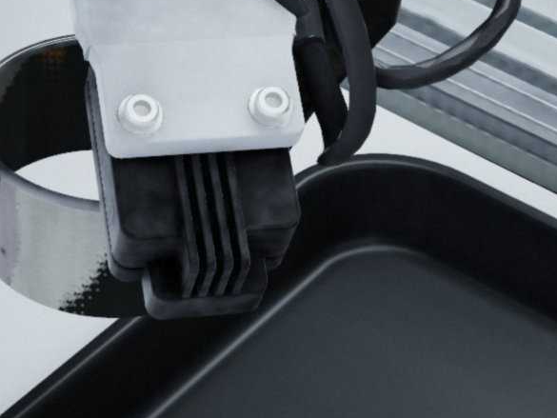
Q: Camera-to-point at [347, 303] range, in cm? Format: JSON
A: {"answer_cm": 62.7}
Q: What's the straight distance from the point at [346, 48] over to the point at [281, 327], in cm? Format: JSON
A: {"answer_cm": 23.9}
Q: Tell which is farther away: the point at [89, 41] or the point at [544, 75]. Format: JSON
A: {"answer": "point at [544, 75]"}
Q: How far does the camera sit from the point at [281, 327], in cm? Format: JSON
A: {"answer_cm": 61.6}
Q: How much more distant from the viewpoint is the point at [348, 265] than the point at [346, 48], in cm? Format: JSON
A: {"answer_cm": 25.4}
